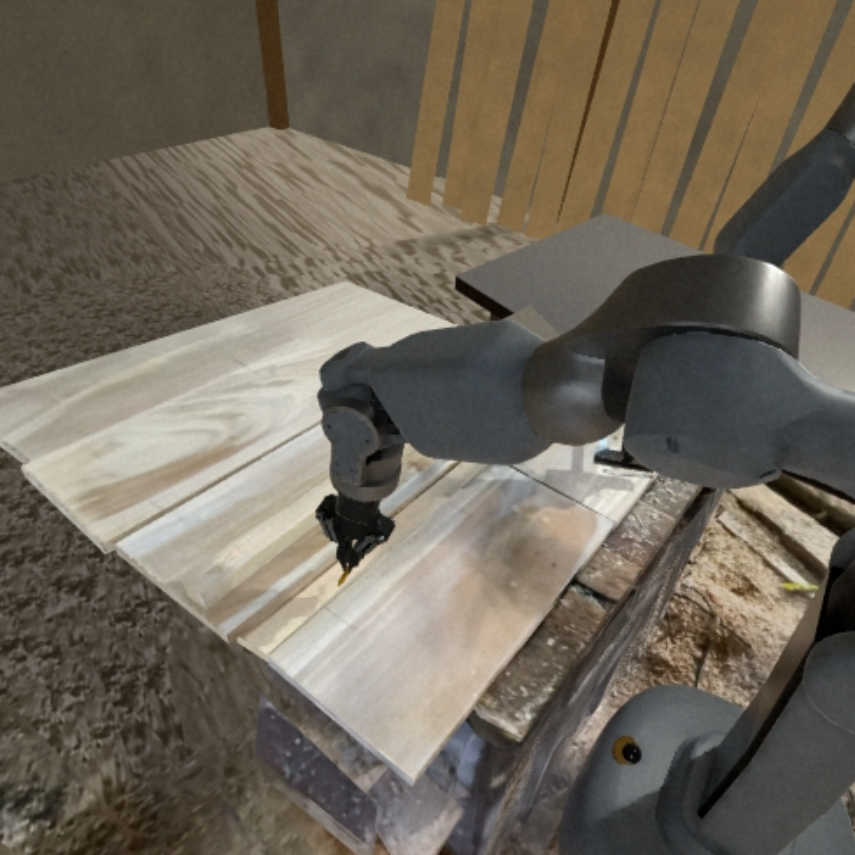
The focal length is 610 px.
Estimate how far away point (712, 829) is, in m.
1.08
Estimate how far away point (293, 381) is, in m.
1.16
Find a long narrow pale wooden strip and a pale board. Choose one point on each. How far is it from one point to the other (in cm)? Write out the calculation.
Long narrow pale wooden strip: at (303, 519), depth ~ 87.2 cm
Pale board: at (423, 645), depth ~ 80.7 cm
Gap in the image plane ~ 24.1 cm
Depth gap = 87.2 - 80.7 = 6.5 cm
Straight-line distance = sqrt(gap in the image plane**2 + depth gap**2) = sqrt(24.1**2 + 6.5**2) = 25.0 cm
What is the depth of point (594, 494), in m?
1.06
